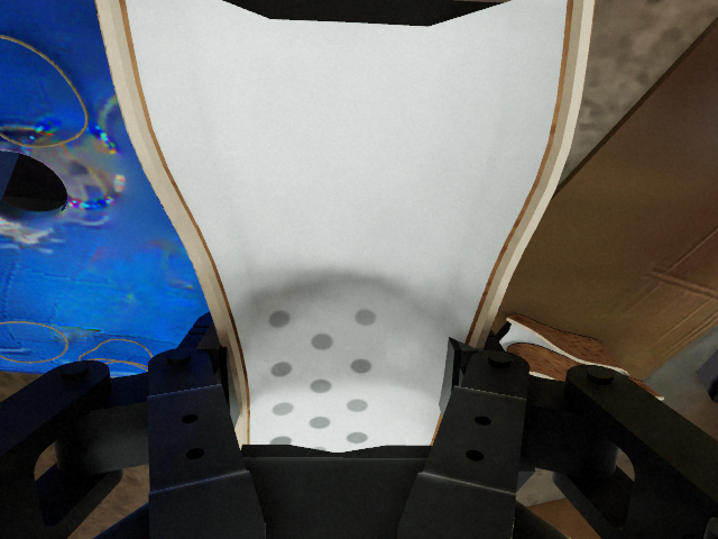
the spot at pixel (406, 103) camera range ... 11 cm
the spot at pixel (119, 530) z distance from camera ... 7 cm
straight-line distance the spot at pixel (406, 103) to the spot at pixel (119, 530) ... 8 cm
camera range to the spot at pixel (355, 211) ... 12 cm
